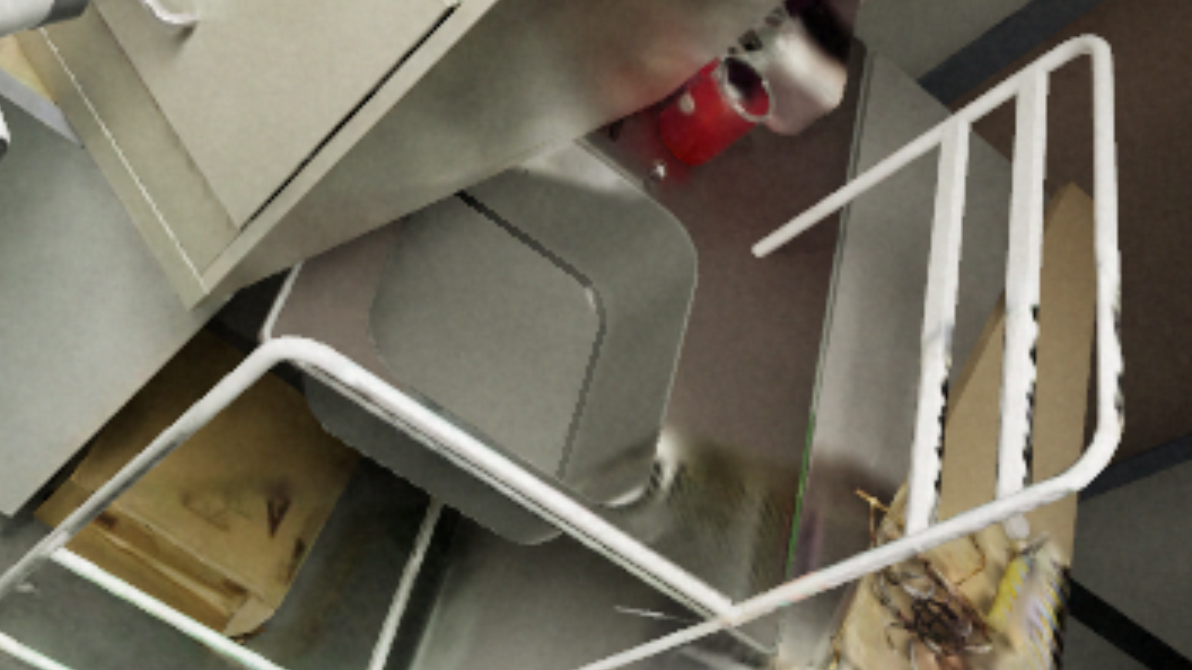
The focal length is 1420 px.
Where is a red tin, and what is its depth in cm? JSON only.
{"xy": [722, 113], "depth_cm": 158.6}
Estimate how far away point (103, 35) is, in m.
1.10
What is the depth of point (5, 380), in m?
1.55
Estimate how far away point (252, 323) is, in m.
2.25
